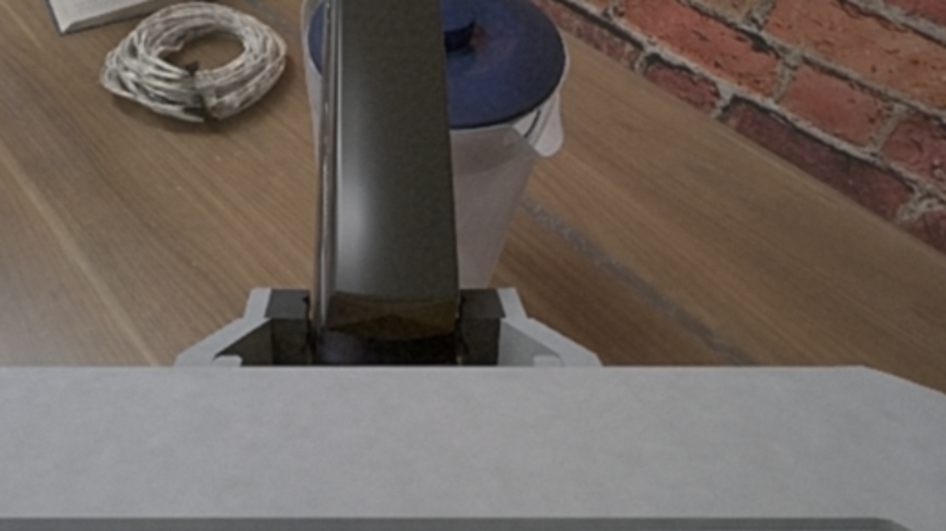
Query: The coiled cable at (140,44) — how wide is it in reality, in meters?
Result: 0.159
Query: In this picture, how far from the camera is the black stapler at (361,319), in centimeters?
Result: 16.9
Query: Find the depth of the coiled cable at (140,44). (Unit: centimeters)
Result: 78.8
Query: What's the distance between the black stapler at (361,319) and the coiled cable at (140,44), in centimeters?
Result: 68.7
